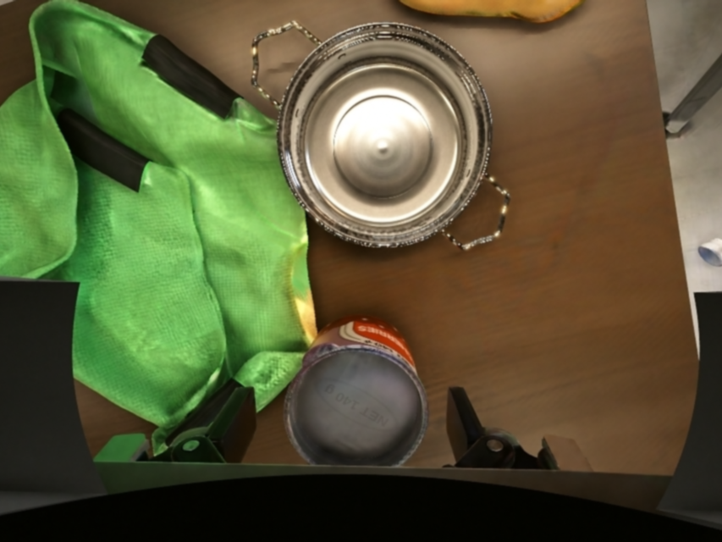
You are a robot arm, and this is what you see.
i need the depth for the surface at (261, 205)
21.6 centimeters
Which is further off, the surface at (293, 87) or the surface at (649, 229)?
the surface at (649, 229)
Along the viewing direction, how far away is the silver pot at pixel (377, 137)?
21.0 centimeters
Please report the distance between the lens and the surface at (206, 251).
22.0 centimeters
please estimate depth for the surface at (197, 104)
19.6 centimeters
